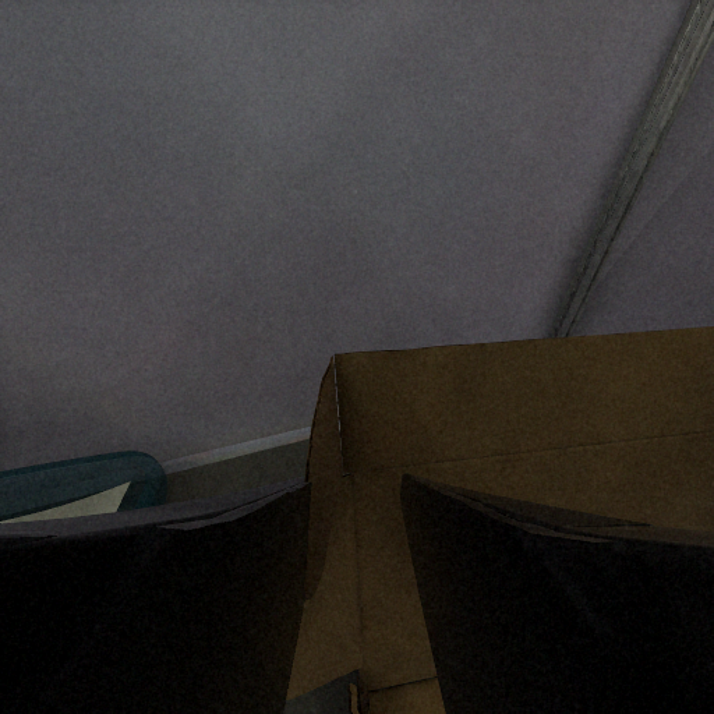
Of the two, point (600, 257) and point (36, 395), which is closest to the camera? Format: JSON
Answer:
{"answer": "point (36, 395)"}
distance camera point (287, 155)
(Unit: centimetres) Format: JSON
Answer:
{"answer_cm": 26.3}
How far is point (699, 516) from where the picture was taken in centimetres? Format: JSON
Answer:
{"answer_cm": 15.1}
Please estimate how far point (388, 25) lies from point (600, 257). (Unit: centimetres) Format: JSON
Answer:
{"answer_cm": 50.5}
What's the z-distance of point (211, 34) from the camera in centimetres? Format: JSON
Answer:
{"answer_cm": 20.9}
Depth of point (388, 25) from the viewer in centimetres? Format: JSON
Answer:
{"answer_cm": 23.9}
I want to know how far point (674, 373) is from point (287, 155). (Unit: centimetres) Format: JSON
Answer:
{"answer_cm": 36.4}
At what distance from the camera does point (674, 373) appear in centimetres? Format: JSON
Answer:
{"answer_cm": 10.9}
